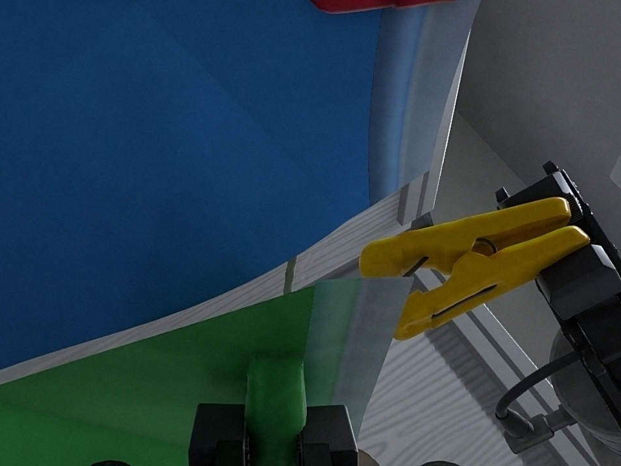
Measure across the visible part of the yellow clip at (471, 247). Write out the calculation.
Actual size ~ 2.2 cm
Edge pixels: (457, 220), (496, 297)
Apparent size = sqrt((496 - 457)**2 + (297 - 220)**2) = 86 px
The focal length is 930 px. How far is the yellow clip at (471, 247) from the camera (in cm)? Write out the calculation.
Distance from the camera = focal length * actual size / apparent size = 930 * 2.2 / 86 = 23.8 cm
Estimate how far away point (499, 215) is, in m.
0.233
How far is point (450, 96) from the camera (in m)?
0.770
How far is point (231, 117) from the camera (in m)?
0.121
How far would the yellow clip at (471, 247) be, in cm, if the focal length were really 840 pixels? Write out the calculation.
Distance from the camera = focal length * actual size / apparent size = 840 * 2.2 / 86 = 21.5 cm
